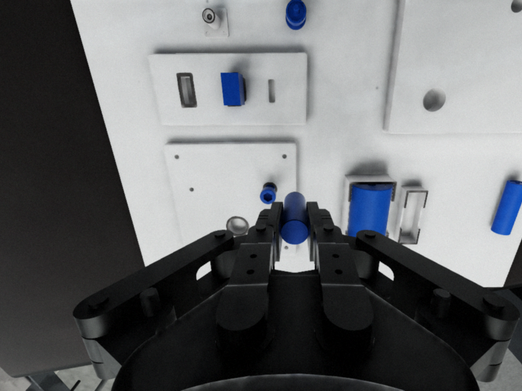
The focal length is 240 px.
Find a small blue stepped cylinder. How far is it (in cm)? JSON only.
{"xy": [294, 15], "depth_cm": 16.2}
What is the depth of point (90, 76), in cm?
19.3
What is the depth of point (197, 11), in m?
0.172
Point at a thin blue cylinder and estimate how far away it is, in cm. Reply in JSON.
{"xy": [517, 190], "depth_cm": 20.7}
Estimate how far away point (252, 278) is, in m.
0.074
